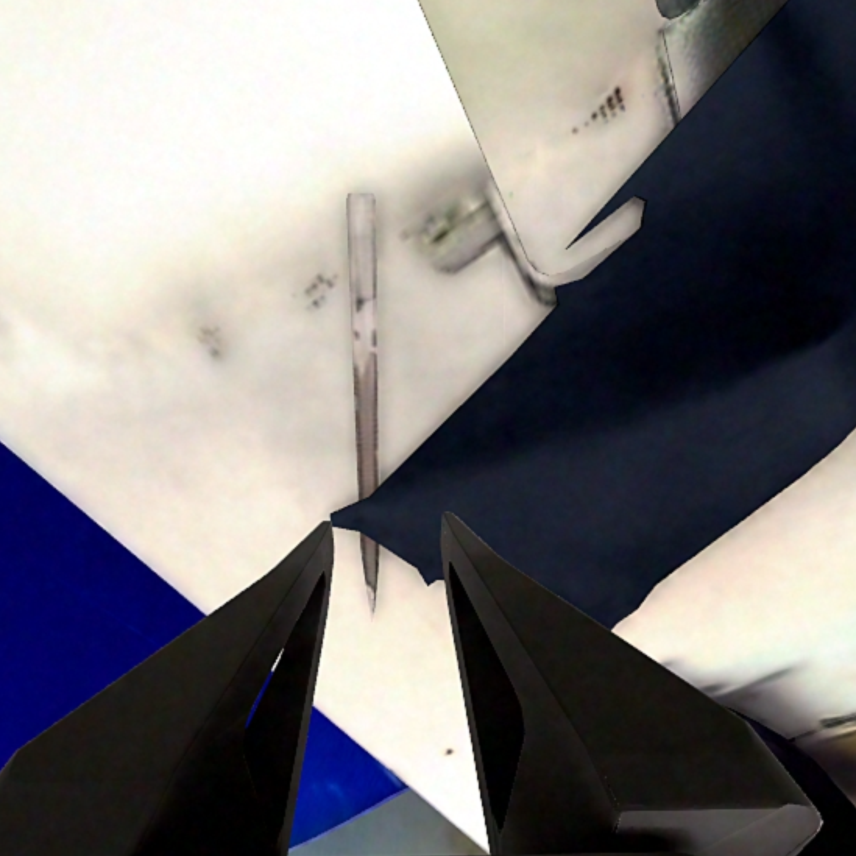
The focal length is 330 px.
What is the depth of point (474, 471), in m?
0.163
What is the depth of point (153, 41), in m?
0.115
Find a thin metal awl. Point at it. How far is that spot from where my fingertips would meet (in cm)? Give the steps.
Where the fingertips would meet: at (387, 533), depth ≈ 11.0 cm
Thin metal awl: at (362, 353), depth ≈ 15.1 cm
Ahead = object depth - fingertip depth = 15.1 - 11.0 = 4.1 cm
Right of the fingertips ≈ -1.2 cm
Down from the fingertips ≈ -6.5 cm
Straight-line distance = √(ahead² + right² + down²) = √(4.1² + (-1.2)² + (-6.5)²) = 7.8 cm
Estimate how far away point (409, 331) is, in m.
0.150
